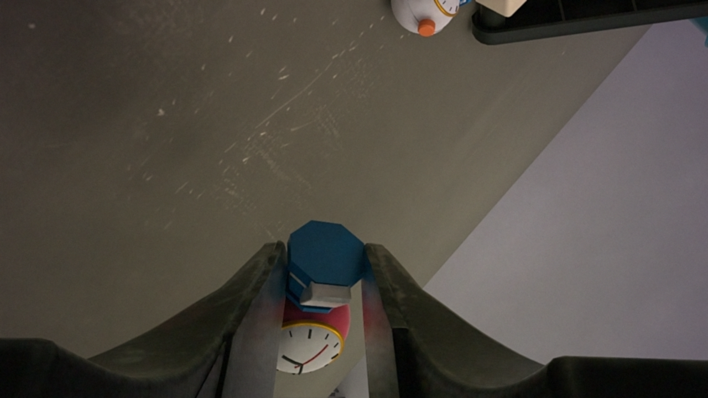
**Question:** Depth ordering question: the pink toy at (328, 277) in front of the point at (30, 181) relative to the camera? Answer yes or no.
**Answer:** Yes.

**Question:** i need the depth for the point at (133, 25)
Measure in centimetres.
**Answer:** 17.2 cm.

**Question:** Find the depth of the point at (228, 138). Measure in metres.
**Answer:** 0.235 m.

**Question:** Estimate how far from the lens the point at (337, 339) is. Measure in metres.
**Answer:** 0.152 m.

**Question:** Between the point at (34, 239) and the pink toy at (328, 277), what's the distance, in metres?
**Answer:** 0.121 m.

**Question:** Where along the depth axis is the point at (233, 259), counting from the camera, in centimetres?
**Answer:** 29.7 cm.

